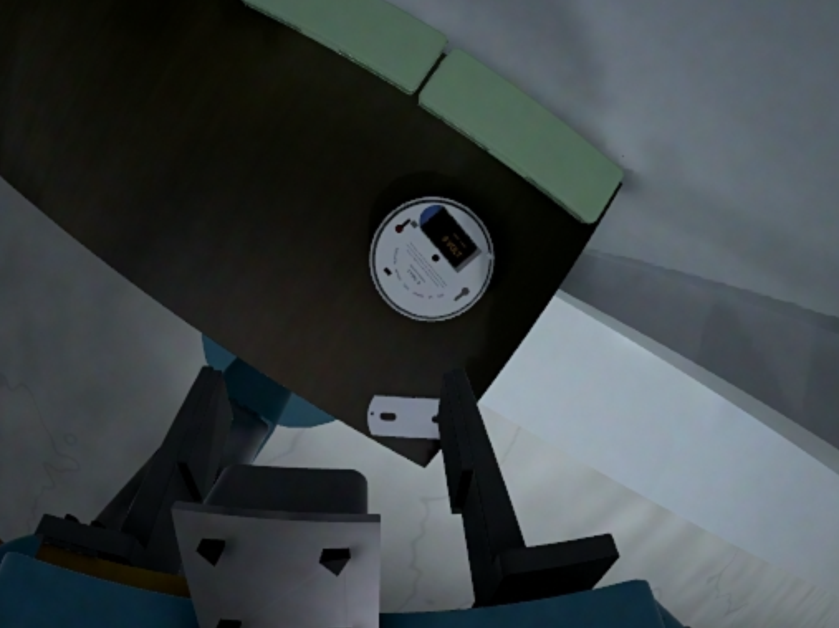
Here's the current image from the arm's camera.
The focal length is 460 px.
> Before the grasp: does the white smoke detector at pixel (397, 258) fit within a 20 cm grip aperture?
A: No
B: Yes
B
> The light grey mounting plate at pixel (422, 423) or the black battery at pixel (462, 247), which one's closer?
A: the black battery
B: the light grey mounting plate
A
